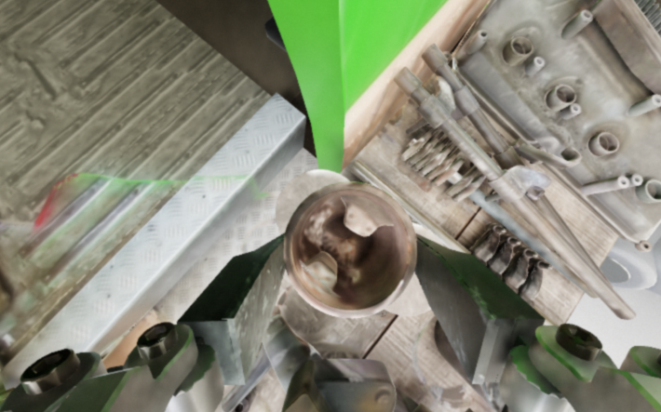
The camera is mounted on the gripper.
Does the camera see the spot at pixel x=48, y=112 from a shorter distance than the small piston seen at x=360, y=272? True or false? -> false
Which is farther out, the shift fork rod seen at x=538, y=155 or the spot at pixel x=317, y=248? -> I'd go with the shift fork rod seen at x=538, y=155.
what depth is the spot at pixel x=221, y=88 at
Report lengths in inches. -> The camera is 16.6 in from the spot at pixel x=221, y=88.
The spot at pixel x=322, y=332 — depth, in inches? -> It's about 8.9 in away.
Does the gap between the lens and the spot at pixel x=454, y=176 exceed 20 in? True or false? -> false
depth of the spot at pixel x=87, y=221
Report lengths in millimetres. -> That's 383 mm.
